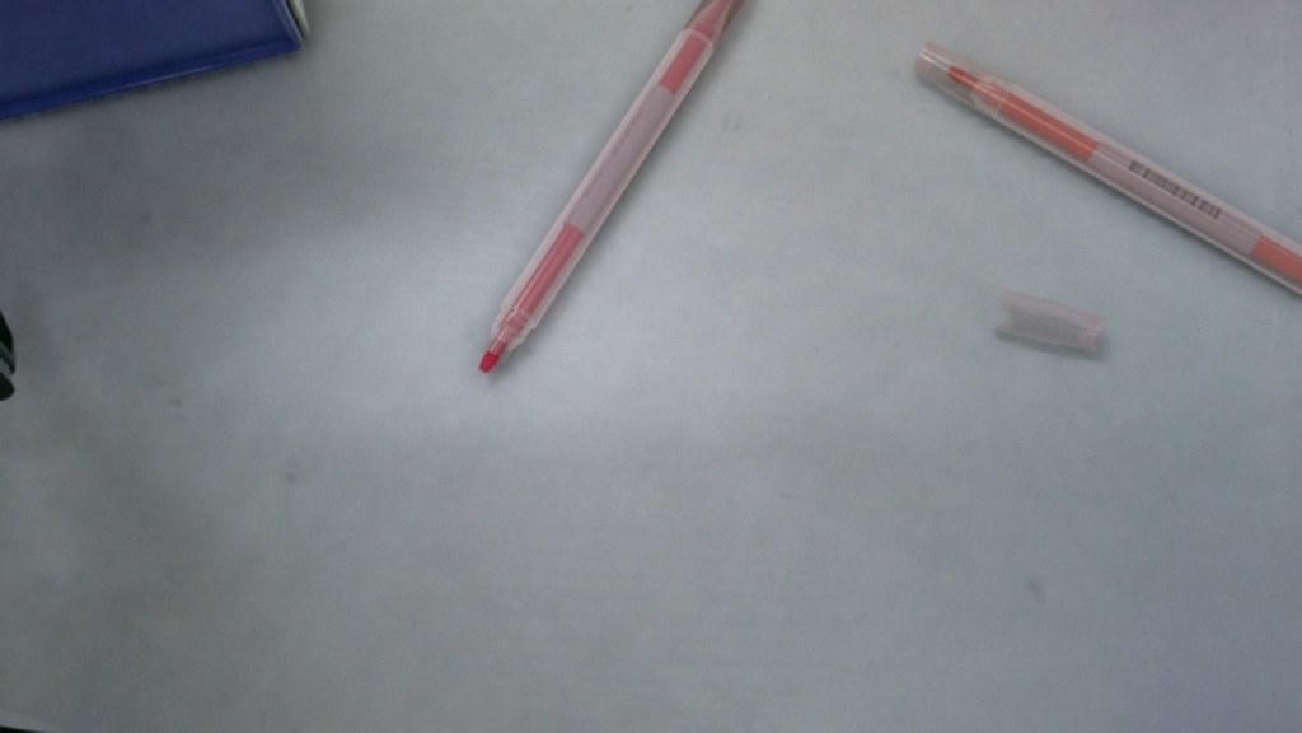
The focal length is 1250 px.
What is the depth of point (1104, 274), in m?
0.342
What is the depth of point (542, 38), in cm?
36.7
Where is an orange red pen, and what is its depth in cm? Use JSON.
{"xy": [1137, 185], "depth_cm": 34.1}
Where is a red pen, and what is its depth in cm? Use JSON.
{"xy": [546, 286], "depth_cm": 33.1}
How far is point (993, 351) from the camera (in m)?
0.335
